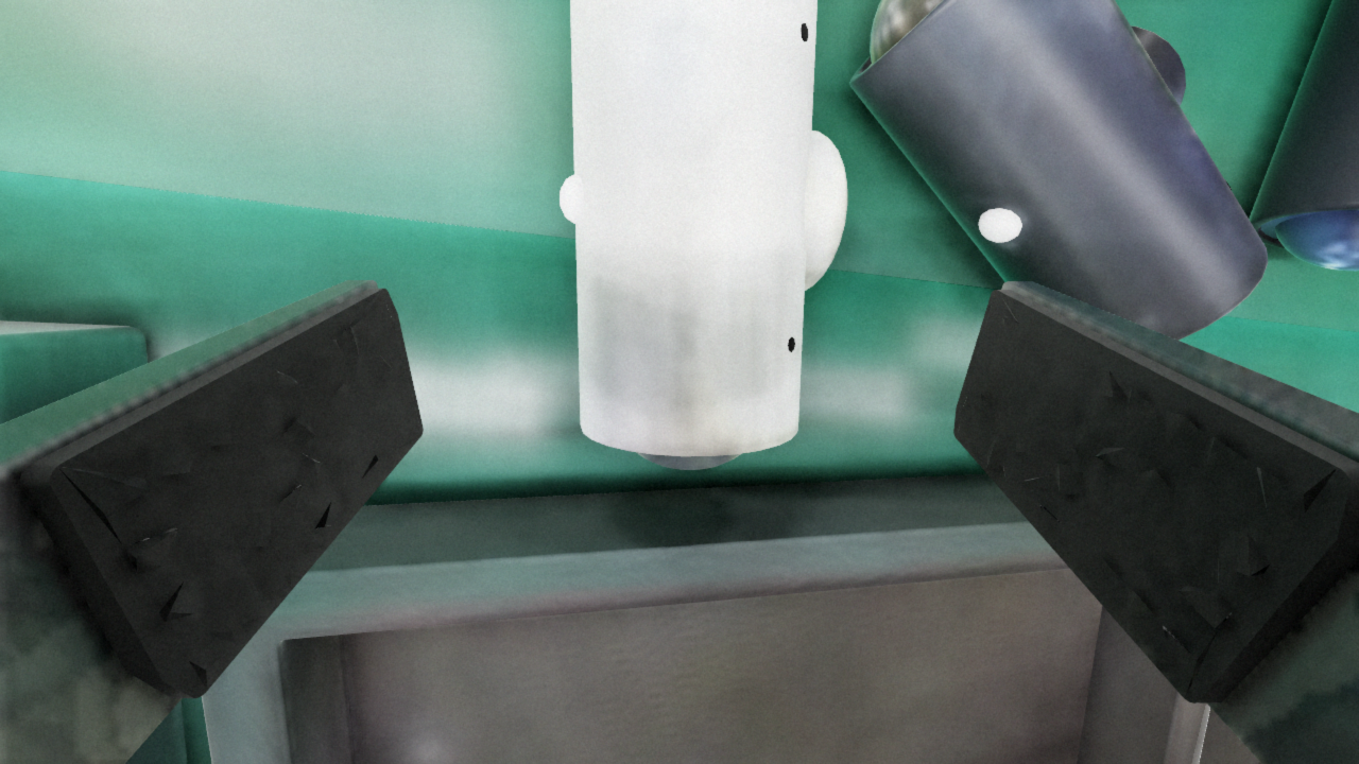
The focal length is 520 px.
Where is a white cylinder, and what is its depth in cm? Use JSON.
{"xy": [720, 134], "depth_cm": 9.3}
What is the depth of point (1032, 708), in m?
0.184
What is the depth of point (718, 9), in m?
0.089
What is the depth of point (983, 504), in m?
0.149
